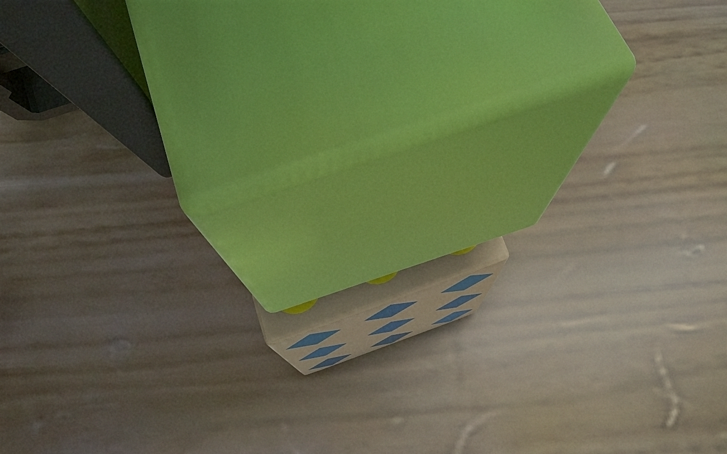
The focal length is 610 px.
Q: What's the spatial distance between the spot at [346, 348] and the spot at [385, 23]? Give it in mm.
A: approximately 105 millimeters
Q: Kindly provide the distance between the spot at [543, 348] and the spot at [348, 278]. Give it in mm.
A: approximately 94 millimeters
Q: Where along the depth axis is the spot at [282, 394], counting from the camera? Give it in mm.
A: approximately 178 millimeters
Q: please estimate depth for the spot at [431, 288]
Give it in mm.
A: approximately 130 millimeters
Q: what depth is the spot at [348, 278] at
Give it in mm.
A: approximately 107 millimeters
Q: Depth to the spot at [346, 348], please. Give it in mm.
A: approximately 160 millimeters
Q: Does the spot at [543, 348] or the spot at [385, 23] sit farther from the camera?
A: the spot at [543, 348]
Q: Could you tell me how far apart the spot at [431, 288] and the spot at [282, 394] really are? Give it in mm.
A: approximately 71 millimeters
